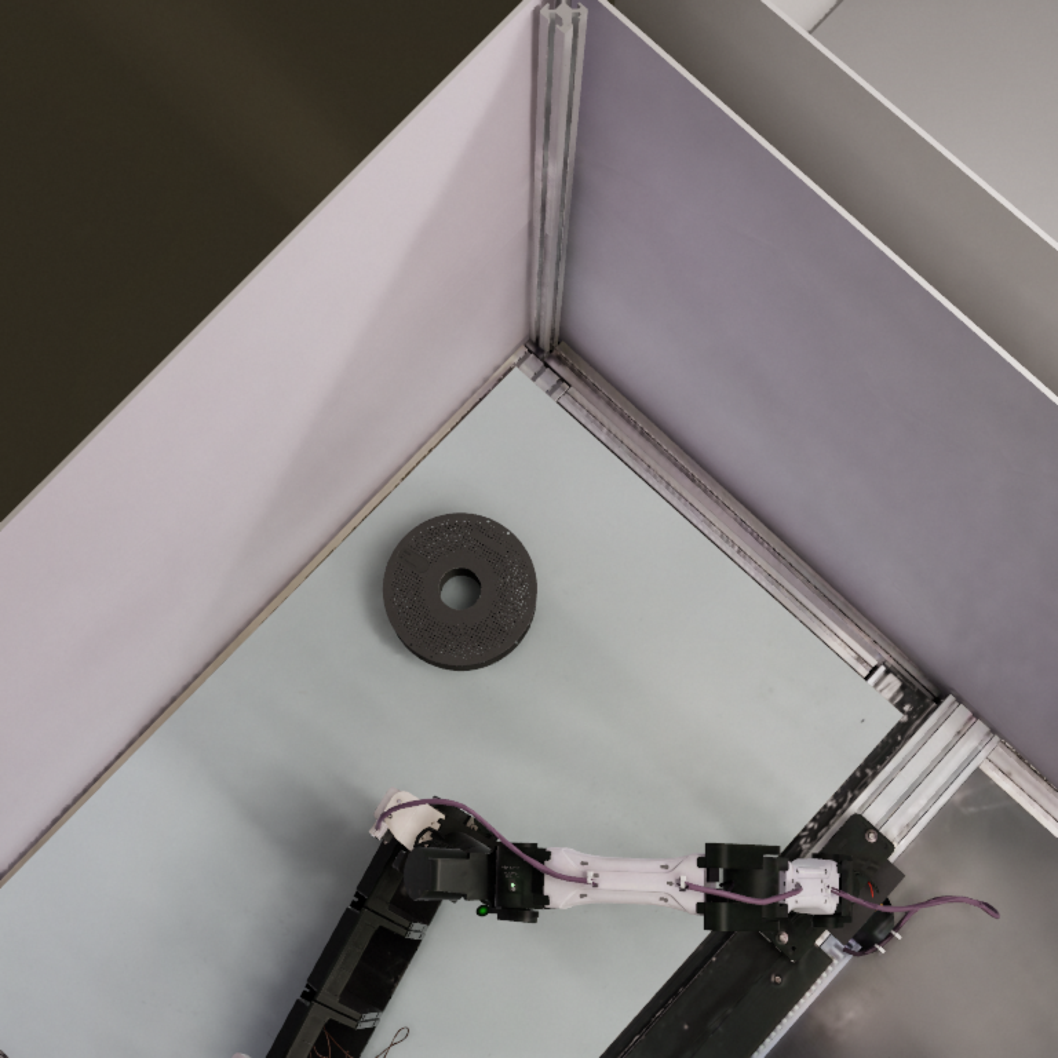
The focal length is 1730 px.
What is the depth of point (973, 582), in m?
1.896
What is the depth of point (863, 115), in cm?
150.8
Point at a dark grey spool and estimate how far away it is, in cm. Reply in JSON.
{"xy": [482, 619], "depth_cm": 230.6}
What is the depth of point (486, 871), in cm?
193.3
